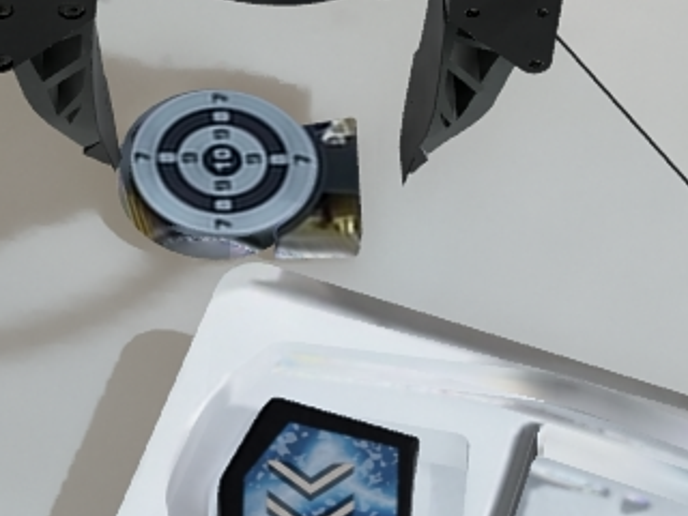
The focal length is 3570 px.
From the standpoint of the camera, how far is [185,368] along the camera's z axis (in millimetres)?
795

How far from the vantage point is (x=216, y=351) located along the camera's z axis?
0.798 metres

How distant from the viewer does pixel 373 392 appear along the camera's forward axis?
31.75 inches

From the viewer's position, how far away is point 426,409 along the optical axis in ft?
2.640

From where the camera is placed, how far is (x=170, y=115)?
863 millimetres

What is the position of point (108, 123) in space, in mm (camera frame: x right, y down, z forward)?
(-55, -31, 837)

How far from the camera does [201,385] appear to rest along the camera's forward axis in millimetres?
793

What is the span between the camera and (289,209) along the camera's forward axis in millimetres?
850

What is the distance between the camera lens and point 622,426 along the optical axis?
2.645 feet

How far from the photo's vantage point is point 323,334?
2.631ft

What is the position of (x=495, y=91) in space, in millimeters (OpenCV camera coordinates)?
(35, -38, 816)

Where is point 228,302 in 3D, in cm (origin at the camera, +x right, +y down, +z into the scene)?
(-2.6, 1.0, 80.6)
